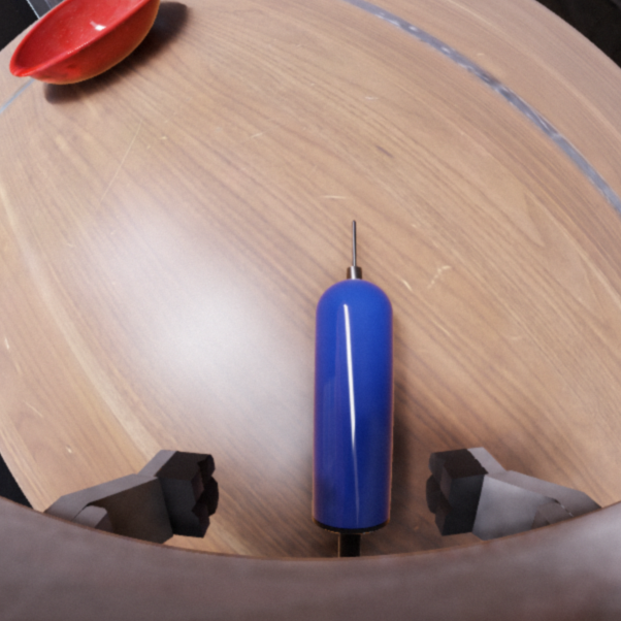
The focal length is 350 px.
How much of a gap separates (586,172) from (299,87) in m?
0.229

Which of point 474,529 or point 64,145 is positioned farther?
point 64,145

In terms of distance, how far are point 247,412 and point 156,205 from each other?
0.134 m

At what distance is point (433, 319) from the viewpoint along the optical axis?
0.177 metres

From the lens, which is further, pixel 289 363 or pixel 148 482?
pixel 289 363

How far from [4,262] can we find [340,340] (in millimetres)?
255

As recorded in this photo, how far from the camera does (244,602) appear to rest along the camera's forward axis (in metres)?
0.028

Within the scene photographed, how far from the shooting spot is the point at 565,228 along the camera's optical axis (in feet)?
0.616

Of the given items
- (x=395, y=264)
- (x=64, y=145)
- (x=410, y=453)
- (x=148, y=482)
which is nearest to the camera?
(x=148, y=482)

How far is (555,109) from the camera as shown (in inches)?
8.32

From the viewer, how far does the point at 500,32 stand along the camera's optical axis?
0.767 feet

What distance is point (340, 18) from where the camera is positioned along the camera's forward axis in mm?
232

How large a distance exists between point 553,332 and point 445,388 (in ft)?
0.266

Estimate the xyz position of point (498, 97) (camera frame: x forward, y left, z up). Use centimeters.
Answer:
(21.1, -14.5, 17.1)

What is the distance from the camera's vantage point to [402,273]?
0.598 feet

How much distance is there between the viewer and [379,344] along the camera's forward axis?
0.141 metres

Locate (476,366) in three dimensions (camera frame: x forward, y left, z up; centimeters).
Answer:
(17.1, -8.9, -3.0)

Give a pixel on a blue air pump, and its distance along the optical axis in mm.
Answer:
[344,353], 140 mm

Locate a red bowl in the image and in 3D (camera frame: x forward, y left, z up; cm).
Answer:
[77, 29], at (22.6, 25.1, 30.1)
